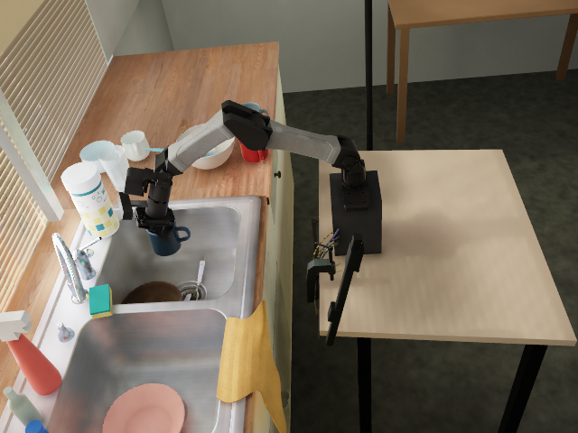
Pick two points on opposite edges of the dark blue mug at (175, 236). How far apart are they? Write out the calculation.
Real size ≈ 12.0 cm
Edge pixels: (151, 244), (190, 232)
Size in the image = √((190 − 151)² + (244 − 232)²) = 41 px
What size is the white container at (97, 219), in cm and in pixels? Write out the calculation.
Real size ≈ 22.9 cm
Edge pixels: (74, 164), (110, 235)
Size in the image = √((110 − 74)² + (235 − 164)²) = 80 px
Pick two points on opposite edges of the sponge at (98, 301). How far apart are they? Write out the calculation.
Real size ≈ 5.8 cm
Edge pixels: (89, 302), (111, 301)
Size in the image = √((111 − 89)² + (302 − 301)²) = 22 px
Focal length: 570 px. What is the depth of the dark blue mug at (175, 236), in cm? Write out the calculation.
Depth = focal length × real size ÷ size in the image = 570 × 12.0 ÷ 41 = 166.8 cm
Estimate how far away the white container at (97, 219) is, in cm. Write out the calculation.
Depth = focal length × real size ÷ size in the image = 570 × 22.9 ÷ 80 = 163.2 cm
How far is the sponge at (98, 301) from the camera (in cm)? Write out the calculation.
Depth = focal length × real size ÷ size in the image = 570 × 5.8 ÷ 22 = 150.3 cm
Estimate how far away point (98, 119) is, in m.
2.173
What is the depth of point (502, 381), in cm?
220.5
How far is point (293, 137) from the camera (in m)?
1.448
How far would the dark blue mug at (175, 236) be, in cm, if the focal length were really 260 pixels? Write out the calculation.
Depth = focal length × real size ÷ size in the image = 260 × 12.0 ÷ 41 = 76.1 cm
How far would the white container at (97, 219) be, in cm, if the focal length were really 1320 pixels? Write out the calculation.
Depth = focal length × real size ÷ size in the image = 1320 × 22.9 ÷ 80 = 377.8 cm
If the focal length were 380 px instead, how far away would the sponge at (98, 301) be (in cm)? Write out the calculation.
Depth = focal length × real size ÷ size in the image = 380 × 5.8 ÷ 22 = 100.2 cm
